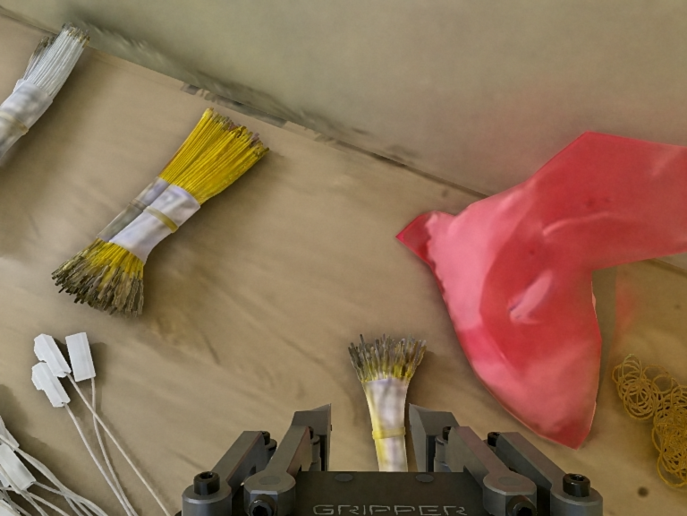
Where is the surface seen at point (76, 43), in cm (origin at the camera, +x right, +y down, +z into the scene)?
(-17.8, -14.3, 34.9)

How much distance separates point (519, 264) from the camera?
9.33 inches

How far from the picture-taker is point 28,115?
330mm

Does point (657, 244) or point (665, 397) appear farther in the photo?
point (665, 397)

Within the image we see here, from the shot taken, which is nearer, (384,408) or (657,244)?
(657,244)

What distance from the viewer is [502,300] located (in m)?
0.237

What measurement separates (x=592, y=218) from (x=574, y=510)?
0.472 ft

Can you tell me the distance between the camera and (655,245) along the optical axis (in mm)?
231

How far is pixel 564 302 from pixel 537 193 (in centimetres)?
5.3

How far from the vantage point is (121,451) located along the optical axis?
0.924 ft

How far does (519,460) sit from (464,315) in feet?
0.524

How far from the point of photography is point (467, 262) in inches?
11.26

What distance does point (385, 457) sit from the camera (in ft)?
0.895

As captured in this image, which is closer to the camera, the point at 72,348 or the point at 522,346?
the point at 522,346

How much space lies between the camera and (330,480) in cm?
12.8

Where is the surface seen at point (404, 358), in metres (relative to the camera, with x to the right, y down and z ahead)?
(0.033, 0.054, 0.281)

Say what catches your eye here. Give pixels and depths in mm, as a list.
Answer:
- capped wire (41,348): 294 mm
- red plastic bag (539,225): 225 mm

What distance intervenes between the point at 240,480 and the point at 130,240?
195 millimetres
